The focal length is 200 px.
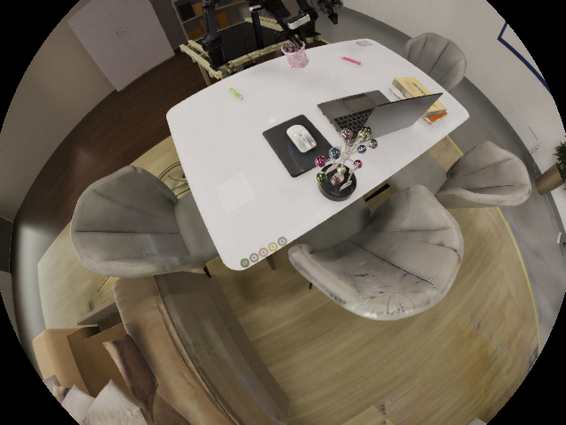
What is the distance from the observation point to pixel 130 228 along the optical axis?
61.6cm

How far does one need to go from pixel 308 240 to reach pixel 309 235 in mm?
22

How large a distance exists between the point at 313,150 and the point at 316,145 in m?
0.022

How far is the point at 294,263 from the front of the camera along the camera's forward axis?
0.455 meters

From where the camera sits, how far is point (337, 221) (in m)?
0.792

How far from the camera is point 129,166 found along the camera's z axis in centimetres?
61.5

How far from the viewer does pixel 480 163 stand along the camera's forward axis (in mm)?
589

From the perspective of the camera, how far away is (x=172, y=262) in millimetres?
566

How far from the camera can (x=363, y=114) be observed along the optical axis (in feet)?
1.963

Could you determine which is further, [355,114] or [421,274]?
[355,114]

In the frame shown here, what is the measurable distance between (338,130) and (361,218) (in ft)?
1.239

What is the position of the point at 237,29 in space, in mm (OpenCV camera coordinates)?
(-345, -1382, 1062)

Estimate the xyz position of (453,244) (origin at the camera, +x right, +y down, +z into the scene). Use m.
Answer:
(0.376, 0.071, 0.332)

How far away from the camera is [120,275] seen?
0.431 meters

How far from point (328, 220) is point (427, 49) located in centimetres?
142.4

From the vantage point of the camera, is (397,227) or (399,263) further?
(397,227)

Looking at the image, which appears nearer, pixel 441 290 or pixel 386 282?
pixel 441 290
